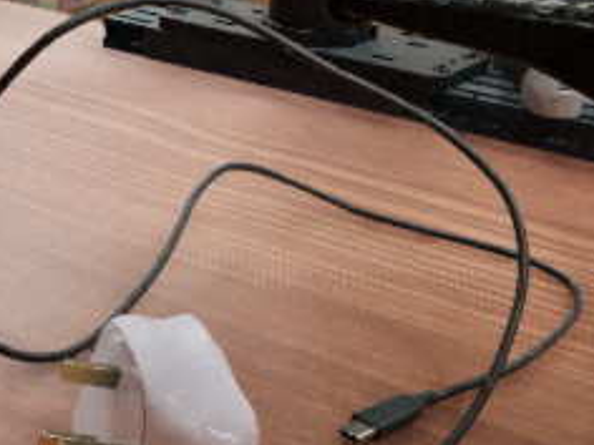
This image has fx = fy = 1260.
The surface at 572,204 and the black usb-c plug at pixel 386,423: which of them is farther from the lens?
the surface at 572,204
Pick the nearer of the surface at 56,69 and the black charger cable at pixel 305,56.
the black charger cable at pixel 305,56
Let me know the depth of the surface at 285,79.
75.1cm
